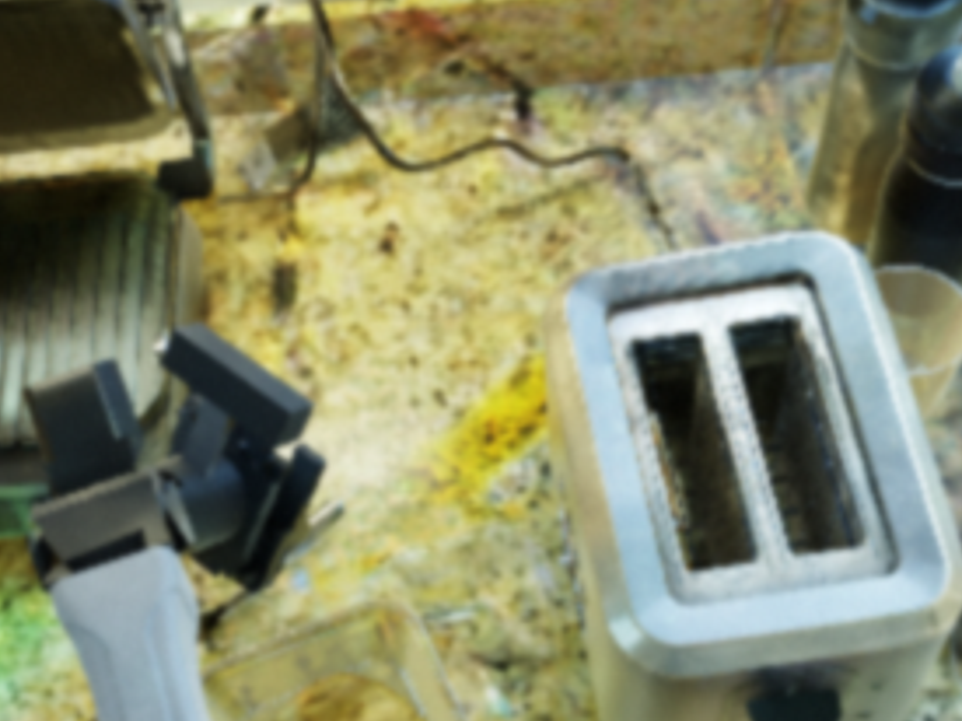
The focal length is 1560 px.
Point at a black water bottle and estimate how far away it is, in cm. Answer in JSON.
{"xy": [946, 225], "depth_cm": 97.3}
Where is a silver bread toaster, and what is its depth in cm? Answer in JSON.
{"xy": [820, 411], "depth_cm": 88.1}
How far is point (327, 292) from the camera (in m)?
1.18
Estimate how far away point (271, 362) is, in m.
1.16
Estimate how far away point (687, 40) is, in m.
1.18
